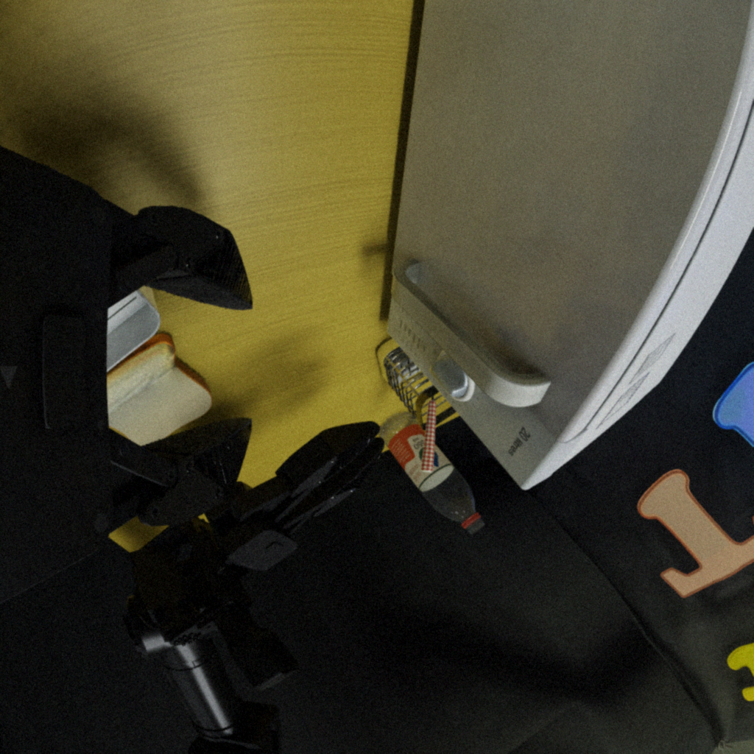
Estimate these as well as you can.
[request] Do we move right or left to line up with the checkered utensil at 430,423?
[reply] right
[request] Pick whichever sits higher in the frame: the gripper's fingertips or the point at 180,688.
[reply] the gripper's fingertips
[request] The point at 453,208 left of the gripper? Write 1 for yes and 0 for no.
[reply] 0
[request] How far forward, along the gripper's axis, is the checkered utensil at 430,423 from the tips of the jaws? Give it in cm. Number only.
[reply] 27.2
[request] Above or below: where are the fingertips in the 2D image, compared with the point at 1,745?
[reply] above
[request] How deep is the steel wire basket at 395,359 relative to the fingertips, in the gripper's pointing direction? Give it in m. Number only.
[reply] 0.313
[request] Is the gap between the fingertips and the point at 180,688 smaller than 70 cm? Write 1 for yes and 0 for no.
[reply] 1
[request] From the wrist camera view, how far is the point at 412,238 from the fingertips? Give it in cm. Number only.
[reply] 20.0
